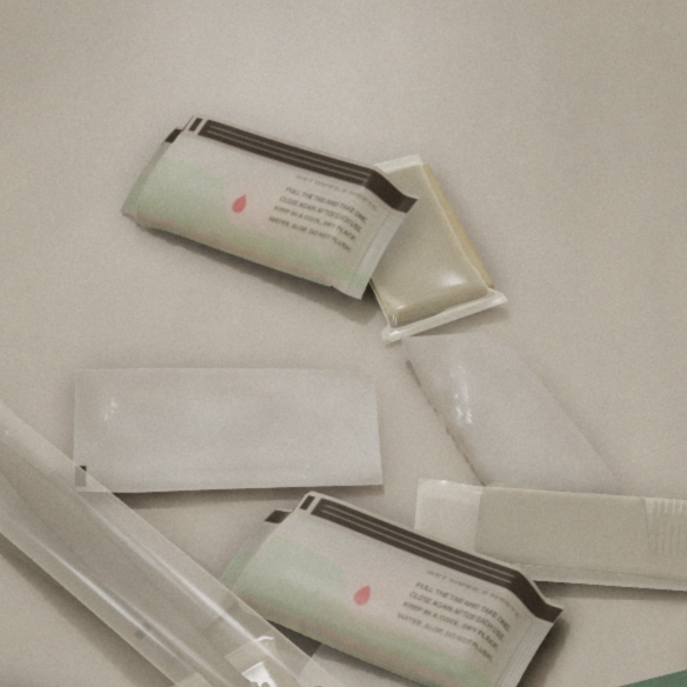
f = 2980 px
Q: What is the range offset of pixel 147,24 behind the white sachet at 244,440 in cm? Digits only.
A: 13.7
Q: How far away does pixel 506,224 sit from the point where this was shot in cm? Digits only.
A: 97.3
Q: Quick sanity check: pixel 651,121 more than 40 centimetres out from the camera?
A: yep
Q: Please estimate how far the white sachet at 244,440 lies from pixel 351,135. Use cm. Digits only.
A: 14.3
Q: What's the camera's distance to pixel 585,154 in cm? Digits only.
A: 99.3
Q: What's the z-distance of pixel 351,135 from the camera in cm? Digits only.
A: 100.2
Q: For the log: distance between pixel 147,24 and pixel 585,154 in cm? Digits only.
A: 16.4
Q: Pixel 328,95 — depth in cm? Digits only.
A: 101.6
